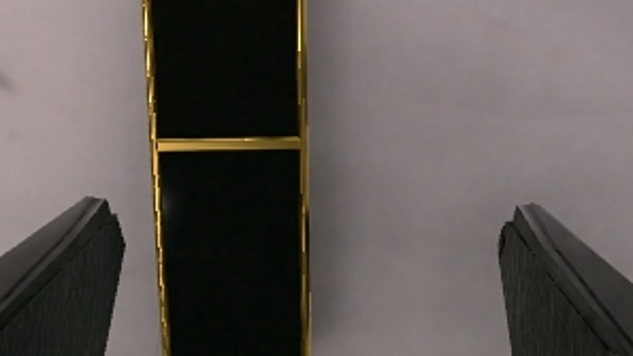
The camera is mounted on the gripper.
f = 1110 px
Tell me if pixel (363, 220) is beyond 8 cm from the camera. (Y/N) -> Y
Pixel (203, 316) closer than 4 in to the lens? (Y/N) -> N
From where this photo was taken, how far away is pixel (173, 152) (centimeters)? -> 15.7 cm
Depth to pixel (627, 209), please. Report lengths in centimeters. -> 18.6 cm
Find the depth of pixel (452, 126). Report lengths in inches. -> 7.1 in
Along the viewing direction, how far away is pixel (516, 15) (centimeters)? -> 17.4 cm
